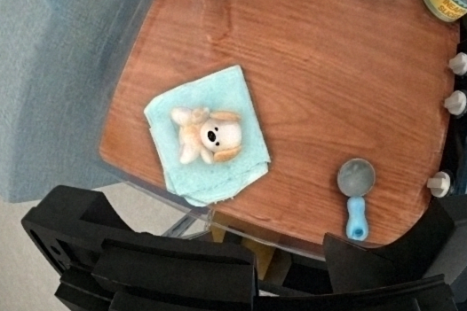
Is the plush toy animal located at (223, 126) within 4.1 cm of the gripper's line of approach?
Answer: No
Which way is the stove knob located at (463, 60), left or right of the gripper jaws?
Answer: That's right.
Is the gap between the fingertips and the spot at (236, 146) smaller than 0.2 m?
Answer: Yes
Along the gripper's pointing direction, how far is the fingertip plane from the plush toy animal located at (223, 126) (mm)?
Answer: About 83 mm.
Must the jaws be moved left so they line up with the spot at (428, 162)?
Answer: No
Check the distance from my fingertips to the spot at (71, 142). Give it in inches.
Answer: About 13.2 in.
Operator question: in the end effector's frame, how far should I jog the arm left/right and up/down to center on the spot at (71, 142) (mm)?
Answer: Shift 302 mm to the left and 13 mm down.
